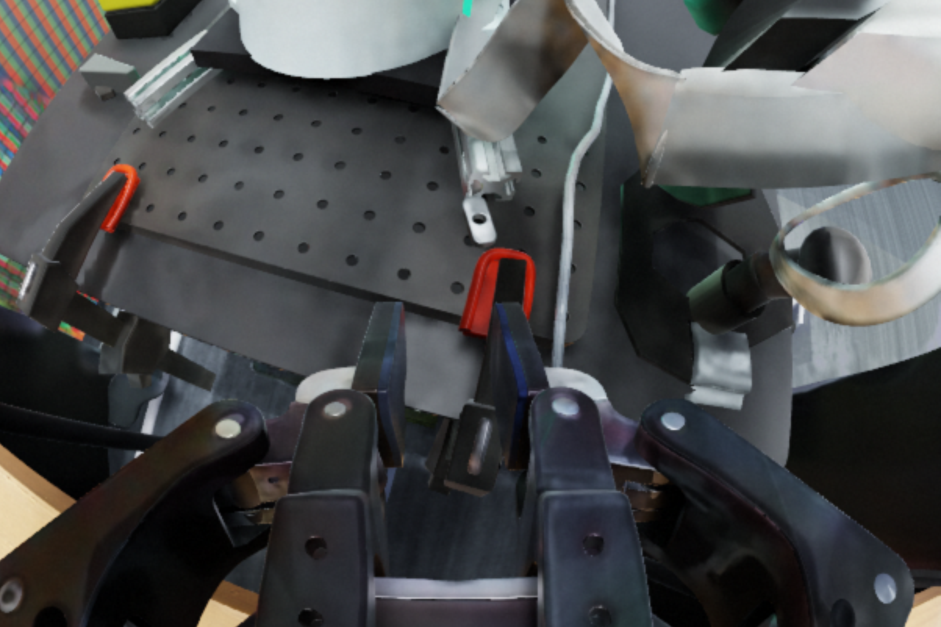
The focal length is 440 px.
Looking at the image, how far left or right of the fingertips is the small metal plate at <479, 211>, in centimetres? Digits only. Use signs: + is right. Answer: 1.7
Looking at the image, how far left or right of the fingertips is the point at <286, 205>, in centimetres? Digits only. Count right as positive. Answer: -8.0
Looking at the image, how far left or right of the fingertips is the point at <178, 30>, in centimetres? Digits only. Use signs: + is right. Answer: -22.9
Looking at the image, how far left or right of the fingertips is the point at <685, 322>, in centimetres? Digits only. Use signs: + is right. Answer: 12.9
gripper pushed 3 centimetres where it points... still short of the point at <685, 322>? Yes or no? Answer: Yes.
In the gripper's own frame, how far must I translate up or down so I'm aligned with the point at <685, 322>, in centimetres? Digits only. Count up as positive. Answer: -4.6
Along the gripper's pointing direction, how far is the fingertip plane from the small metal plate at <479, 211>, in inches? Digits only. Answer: 4.2
